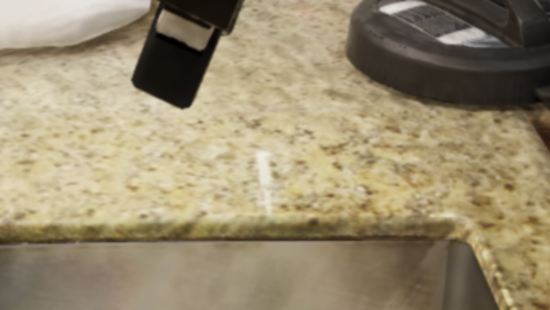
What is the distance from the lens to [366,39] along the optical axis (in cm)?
116.6

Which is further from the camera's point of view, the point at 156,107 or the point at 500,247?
the point at 156,107

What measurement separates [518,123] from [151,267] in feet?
1.15

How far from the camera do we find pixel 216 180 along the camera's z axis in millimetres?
1001

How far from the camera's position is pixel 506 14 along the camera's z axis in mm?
1170

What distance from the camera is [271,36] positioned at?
1.27 m

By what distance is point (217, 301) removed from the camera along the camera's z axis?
983 mm

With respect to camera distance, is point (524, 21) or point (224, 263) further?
point (524, 21)

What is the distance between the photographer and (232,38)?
1.26 m

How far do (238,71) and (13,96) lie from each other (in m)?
0.21

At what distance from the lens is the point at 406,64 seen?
1133mm

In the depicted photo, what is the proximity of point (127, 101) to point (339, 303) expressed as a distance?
273 mm

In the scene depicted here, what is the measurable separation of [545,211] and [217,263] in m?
0.25

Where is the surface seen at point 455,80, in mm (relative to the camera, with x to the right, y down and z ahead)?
(156, -64, 1120)

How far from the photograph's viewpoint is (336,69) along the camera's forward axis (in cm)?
120.2

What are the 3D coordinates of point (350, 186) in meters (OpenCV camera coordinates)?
(0.058, 0.024, 1.000)

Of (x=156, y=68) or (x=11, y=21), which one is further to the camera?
(x=11, y=21)
